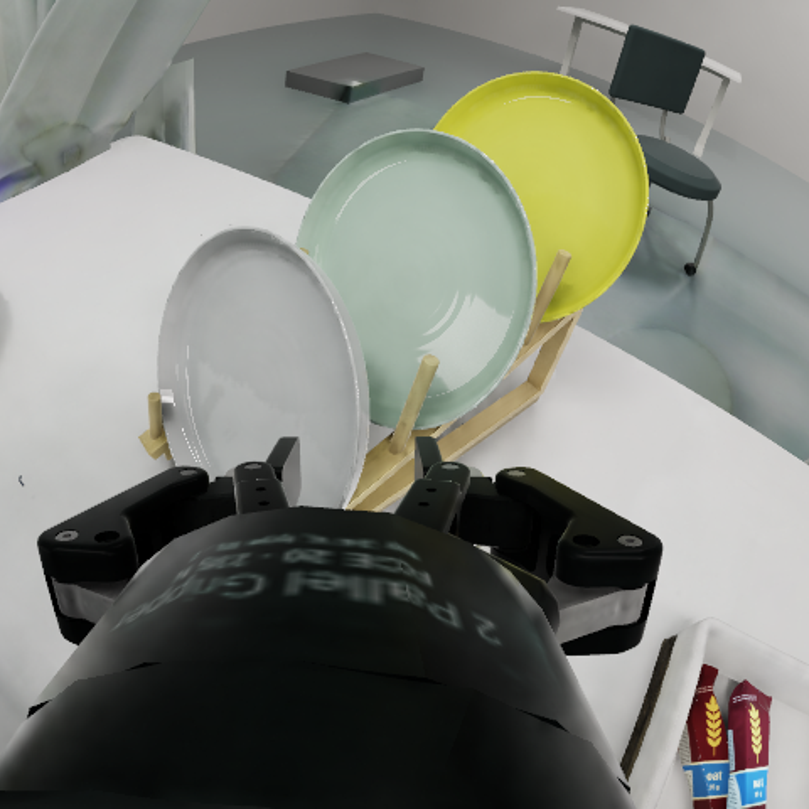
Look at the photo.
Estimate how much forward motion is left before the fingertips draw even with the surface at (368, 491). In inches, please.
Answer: 4.4 inches
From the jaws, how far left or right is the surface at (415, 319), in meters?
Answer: 0.031 meters right
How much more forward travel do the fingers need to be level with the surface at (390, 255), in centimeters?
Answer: 15.7 centimeters
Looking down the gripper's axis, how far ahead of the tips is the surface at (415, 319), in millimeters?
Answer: 142 millimeters
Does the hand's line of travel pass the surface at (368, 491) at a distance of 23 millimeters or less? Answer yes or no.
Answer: no
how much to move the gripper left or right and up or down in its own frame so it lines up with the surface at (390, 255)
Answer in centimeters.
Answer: 1.5 centimeters right / 8.4 centimeters up
